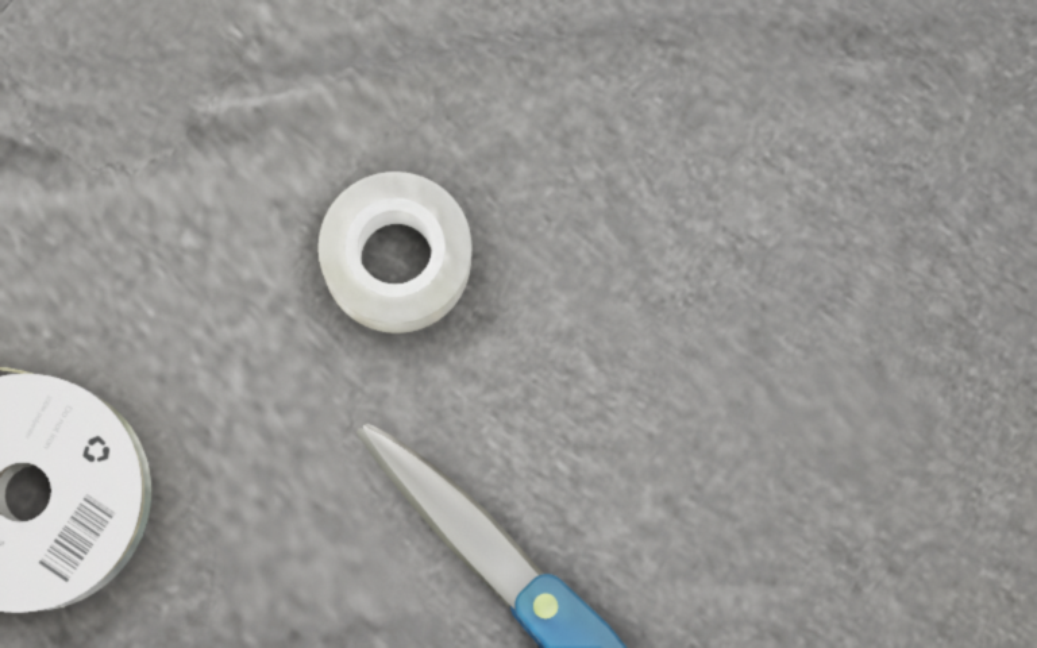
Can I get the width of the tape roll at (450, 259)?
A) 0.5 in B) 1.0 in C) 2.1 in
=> C) 2.1 in
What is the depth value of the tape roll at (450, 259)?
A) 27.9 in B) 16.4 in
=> A) 27.9 in
